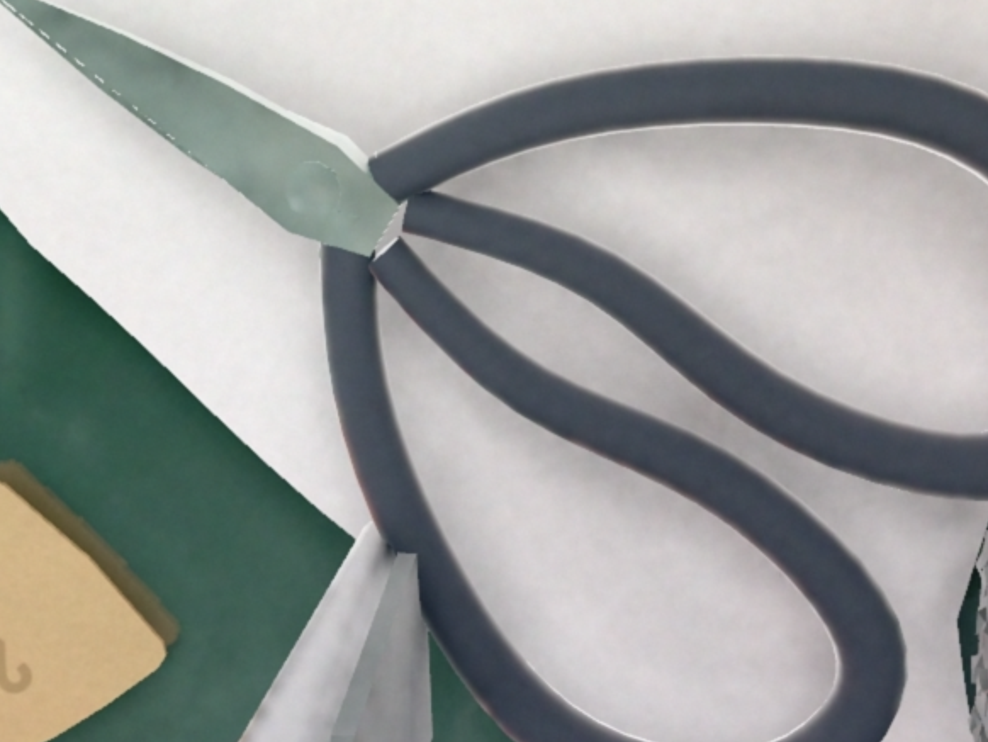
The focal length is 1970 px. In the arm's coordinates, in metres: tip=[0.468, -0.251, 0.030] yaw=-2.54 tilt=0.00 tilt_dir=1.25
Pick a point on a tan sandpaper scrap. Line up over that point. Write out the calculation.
Tan sandpaper scrap: at (2, 632)
Where the gripper would land: (701, 578)
Gap right in the picture ≈ -0.082 m
Gap up in the picture ≈ -0.006 m
Picture right, in the arm's axes = (cos(yaw), sin(yaw)) = (cos(-2.54), sin(-2.54)) = (-0.824, -0.566)
Picture up, in the arm's axes = (-sin(yaw), cos(yaw)) = (0.566, -0.824)
Move = gap right · picture right + gap up · picture up = -0.082 · (-0.824, -0.566) + (-0.006) · (0.566, -0.824) = (0.064, 0.051) m
New position = tip + move = (0.468, -0.251) + (0.064, 0.051) = (0.532, -0.200) m
Length of the move = √(0.064² + 0.051²) = 0.082 m
Lined up already (within 0.02 m)? 0.082 ≥ 0.02, so no
